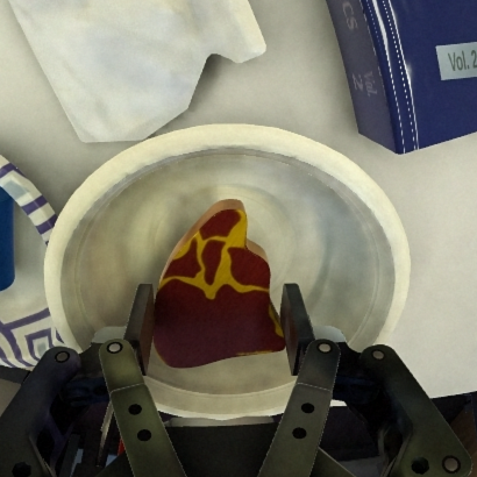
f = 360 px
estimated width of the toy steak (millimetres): 49
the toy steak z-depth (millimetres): 154
